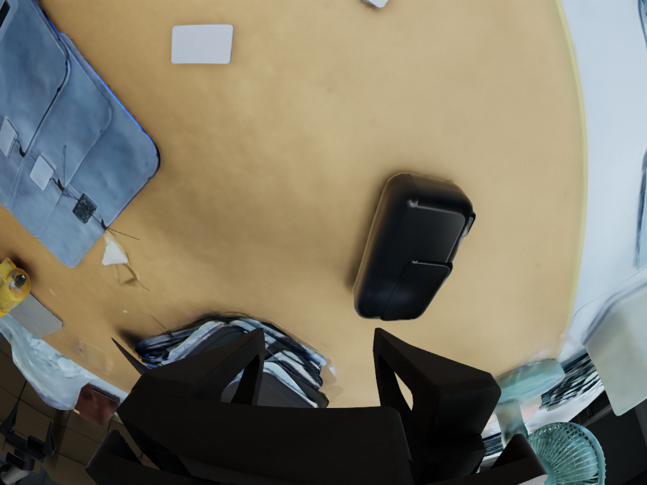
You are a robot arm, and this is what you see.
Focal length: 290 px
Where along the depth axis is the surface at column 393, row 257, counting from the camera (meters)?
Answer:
0.170m or so.
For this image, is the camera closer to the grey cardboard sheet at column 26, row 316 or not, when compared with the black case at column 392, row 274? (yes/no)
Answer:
No
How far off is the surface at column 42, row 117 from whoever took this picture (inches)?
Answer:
4.7in or so.
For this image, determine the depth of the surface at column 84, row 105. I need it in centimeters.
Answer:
Estimated at 12.4cm.
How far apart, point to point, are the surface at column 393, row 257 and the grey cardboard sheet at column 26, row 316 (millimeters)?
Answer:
~563mm
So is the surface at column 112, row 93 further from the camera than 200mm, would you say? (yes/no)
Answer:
No
